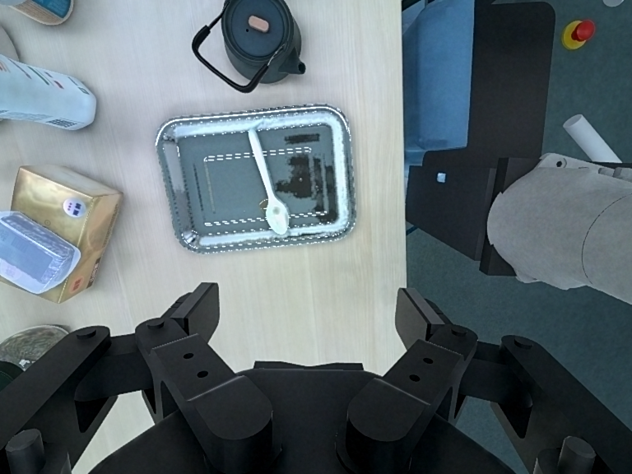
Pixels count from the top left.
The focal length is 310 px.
the dark teapot @ 255,67 distance from lens	362 millimetres.
viewer distance to the gold box @ 61,209	371 millimetres.
the white spoon @ 279,215 range from camera	448 millimetres.
less depth (the silver metal tray @ 206,176 vs the white bottle @ 43,93)	The white bottle.
